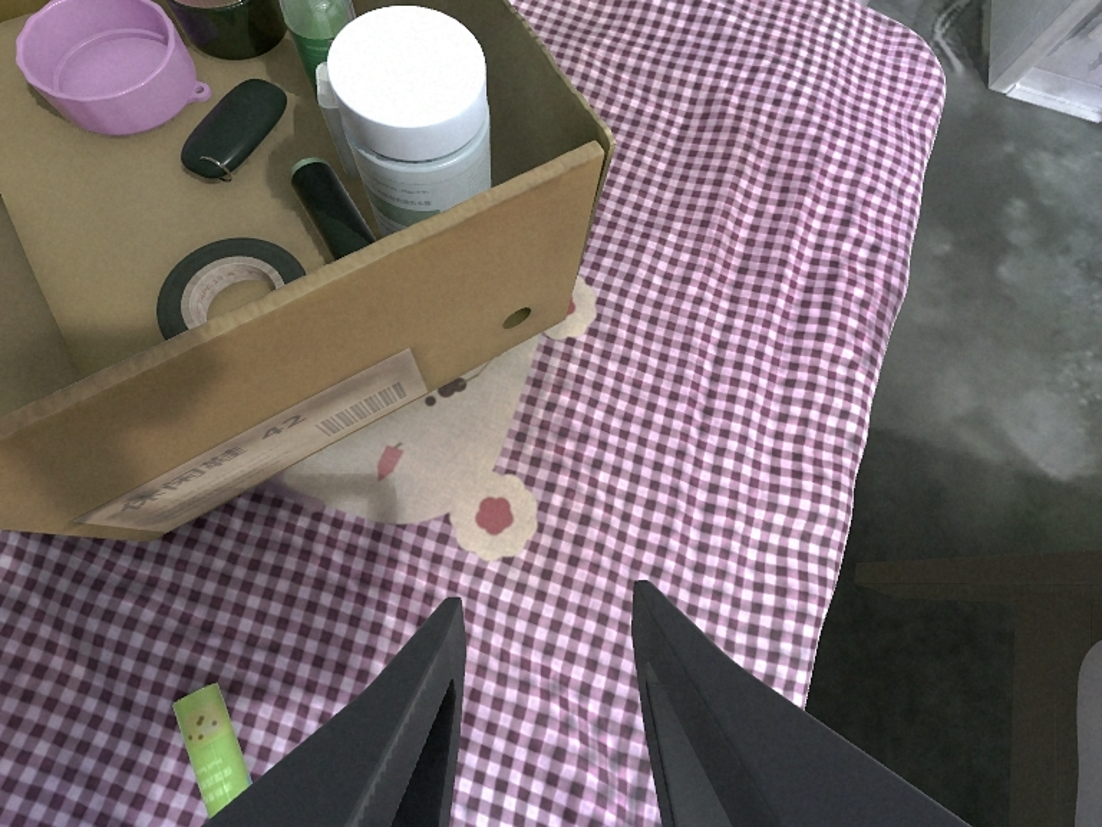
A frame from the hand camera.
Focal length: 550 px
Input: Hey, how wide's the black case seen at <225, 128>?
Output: Looks like 1.1 in.
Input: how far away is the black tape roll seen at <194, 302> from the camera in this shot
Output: It's roughly 9.4 in from the lens.
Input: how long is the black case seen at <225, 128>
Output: About 2.3 in, I think.
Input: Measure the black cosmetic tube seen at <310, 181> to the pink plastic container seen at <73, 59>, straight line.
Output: I get 6.1 in.
